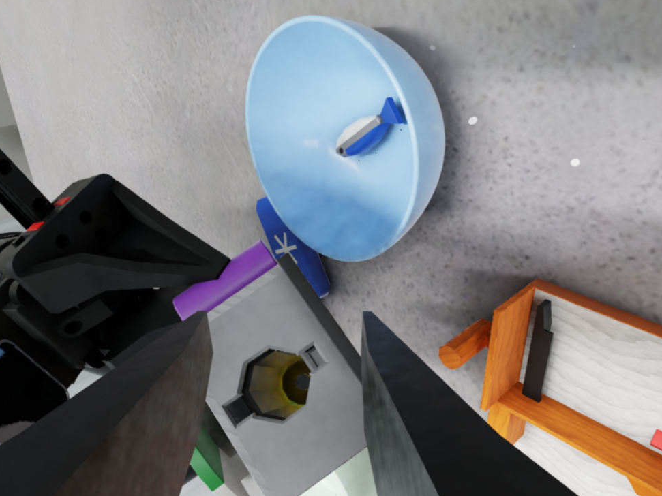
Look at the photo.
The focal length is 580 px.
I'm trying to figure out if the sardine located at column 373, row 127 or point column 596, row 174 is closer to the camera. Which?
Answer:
point column 596, row 174
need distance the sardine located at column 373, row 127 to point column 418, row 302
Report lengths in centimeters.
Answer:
11.6
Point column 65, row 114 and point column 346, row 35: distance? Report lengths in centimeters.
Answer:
51.3
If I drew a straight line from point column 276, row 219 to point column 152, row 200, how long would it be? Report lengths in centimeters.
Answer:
22.7
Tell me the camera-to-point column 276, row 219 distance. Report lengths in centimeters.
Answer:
42.5
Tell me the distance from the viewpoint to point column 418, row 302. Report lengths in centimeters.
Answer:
36.7
